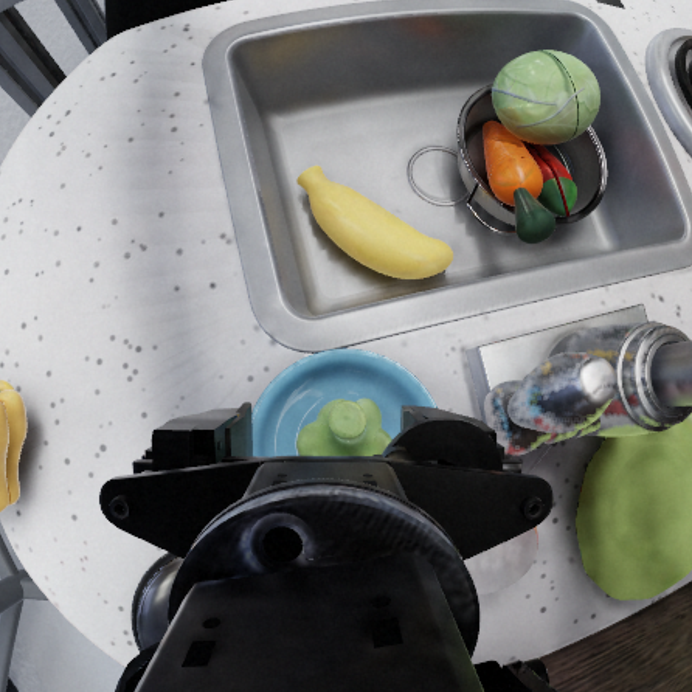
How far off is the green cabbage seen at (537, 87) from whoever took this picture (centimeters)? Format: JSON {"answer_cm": 22.4}
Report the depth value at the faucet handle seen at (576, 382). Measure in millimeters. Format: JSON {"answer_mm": 109}
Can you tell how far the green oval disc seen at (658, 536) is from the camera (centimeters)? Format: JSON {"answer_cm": 20.6}
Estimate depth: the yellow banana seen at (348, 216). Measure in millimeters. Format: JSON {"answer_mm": 252}
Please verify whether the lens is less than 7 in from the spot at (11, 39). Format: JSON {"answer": false}
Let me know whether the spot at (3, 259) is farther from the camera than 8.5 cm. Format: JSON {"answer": true}
